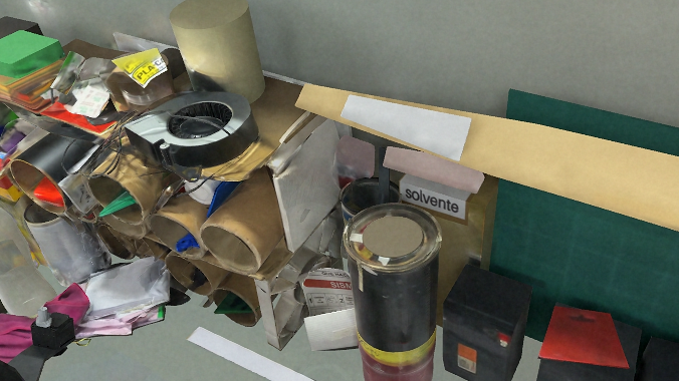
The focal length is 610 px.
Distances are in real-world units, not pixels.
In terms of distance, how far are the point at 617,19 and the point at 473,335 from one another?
15.43 inches

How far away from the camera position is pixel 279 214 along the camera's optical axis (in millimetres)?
768

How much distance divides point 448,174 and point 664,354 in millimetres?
313

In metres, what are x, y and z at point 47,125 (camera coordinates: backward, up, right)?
(-0.808, 0.084, -0.379)

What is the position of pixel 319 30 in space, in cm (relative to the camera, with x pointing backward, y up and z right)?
(-79.5, 20.7, -2.5)

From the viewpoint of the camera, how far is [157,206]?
76.7cm

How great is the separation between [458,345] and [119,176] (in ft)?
1.531

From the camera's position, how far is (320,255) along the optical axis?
2.902 feet

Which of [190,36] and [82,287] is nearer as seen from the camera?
[190,36]

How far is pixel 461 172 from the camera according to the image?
2.278 feet

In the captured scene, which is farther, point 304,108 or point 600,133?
point 304,108

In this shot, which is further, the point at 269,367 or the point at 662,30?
the point at 269,367

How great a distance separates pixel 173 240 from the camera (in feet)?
2.718

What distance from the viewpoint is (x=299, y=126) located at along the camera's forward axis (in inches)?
29.04

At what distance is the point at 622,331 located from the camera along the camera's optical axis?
0.702 meters

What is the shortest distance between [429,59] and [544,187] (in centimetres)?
22.4

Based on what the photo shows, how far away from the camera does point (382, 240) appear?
664 millimetres
